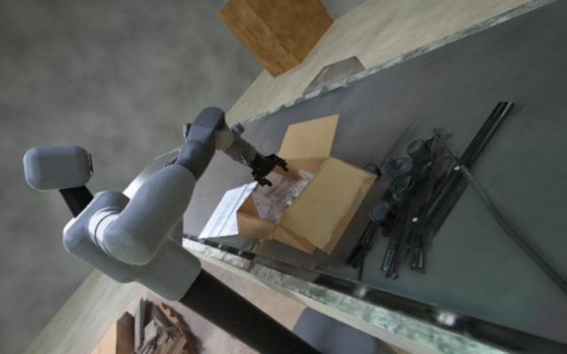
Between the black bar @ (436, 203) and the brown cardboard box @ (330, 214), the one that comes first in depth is the black bar.
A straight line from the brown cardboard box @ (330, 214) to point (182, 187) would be 37.4 centimetres long.
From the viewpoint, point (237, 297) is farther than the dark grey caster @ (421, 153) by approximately 39.3 centimetres.
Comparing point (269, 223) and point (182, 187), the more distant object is point (269, 223).
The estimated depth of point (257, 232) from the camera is 97.6 centimetres.
